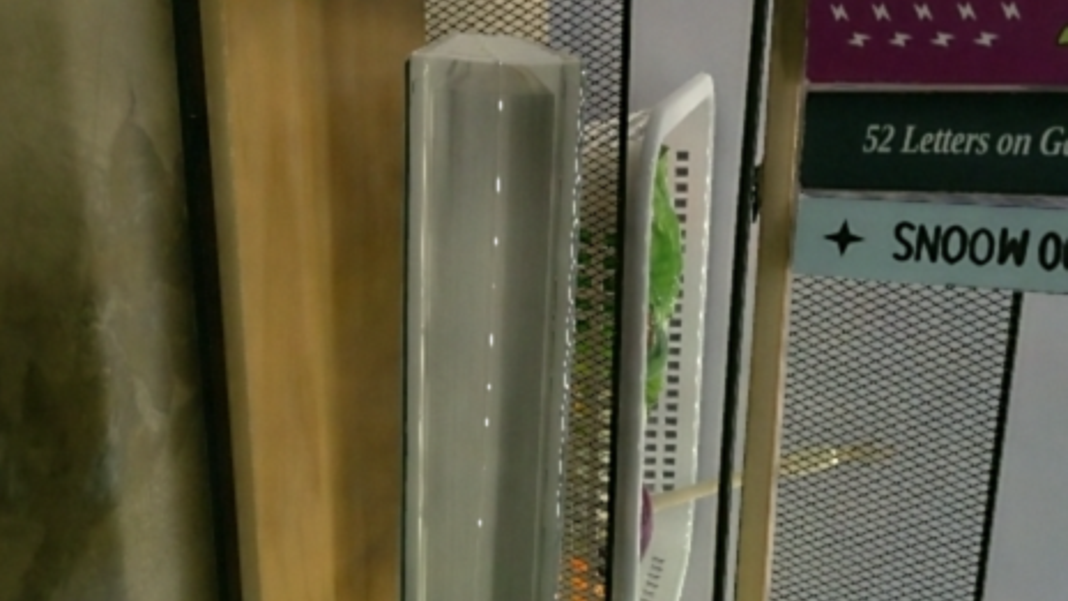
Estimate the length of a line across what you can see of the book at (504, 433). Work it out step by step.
Real span ≈ 1.4 cm
Edges: (400, 432), (568, 434)
Span in the image = √((568 - 400)² + (434 - 432)²) = 168 px
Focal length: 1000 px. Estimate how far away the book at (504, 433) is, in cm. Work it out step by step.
Distance from the camera = focal length · real span / span in the image = 1000 · 1.4 / 168 = 8.3 cm
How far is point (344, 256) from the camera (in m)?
0.36
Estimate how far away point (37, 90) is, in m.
0.23
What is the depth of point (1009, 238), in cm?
22.8
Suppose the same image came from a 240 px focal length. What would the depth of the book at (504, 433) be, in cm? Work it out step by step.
Distance from the camera = focal length · real span / span in the image = 240 · 1.4 / 168 = 2.0 cm
